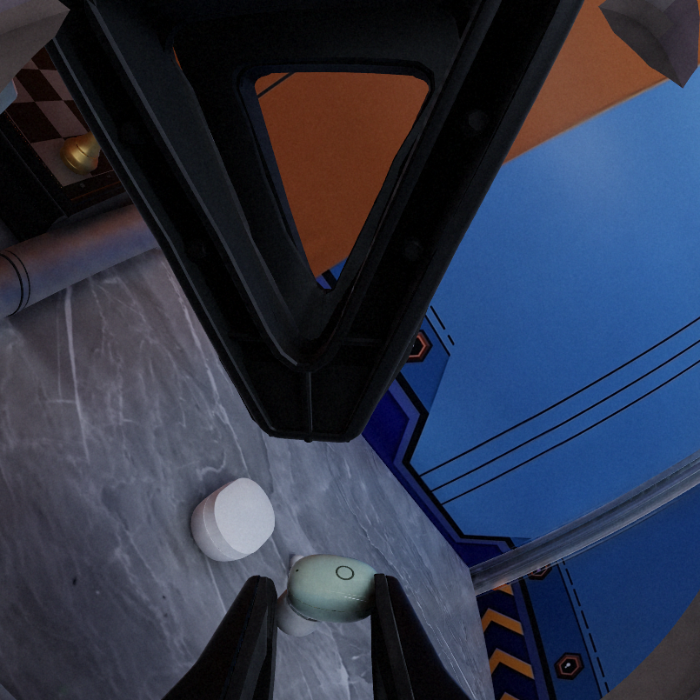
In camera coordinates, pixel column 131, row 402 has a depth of 25 cm.
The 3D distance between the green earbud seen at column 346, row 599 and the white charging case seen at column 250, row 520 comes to 17 cm.
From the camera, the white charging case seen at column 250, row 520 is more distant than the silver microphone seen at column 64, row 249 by 4 cm.
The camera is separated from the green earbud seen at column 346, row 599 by 9 cm.
